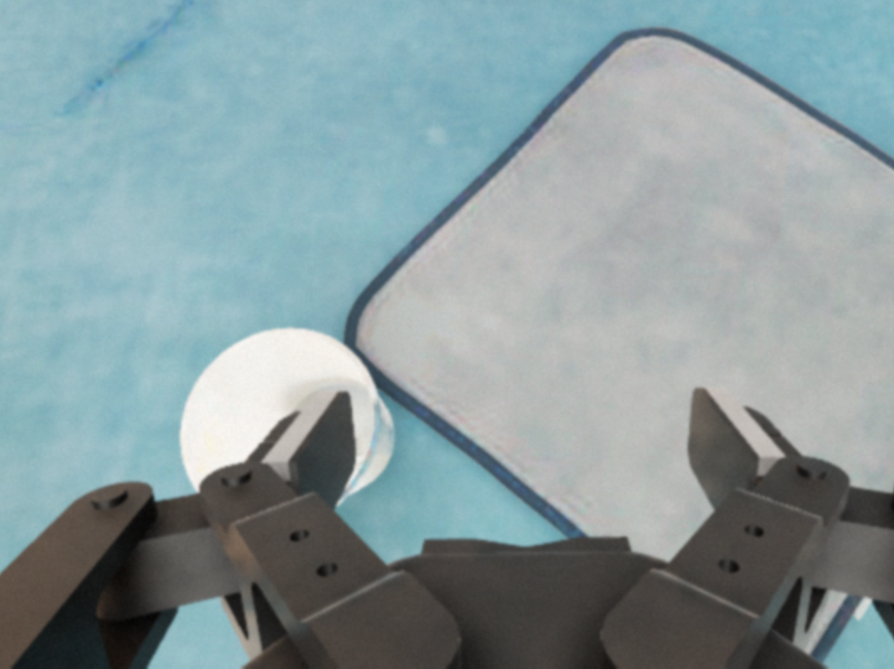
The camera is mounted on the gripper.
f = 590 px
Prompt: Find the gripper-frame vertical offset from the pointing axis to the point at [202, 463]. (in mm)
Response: Down 57 millimetres

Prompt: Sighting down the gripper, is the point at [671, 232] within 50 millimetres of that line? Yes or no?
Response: No

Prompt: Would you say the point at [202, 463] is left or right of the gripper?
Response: Left

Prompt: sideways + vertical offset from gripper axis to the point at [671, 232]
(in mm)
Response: Right 91 millimetres, up 19 millimetres

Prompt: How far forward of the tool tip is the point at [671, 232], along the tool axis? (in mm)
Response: 206 millimetres

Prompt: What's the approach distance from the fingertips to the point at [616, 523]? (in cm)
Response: 12 centimetres

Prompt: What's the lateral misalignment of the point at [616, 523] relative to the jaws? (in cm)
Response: Right 5 centimetres

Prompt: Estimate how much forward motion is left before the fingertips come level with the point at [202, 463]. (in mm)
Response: 73 millimetres

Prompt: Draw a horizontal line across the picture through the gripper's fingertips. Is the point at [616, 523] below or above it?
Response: Below

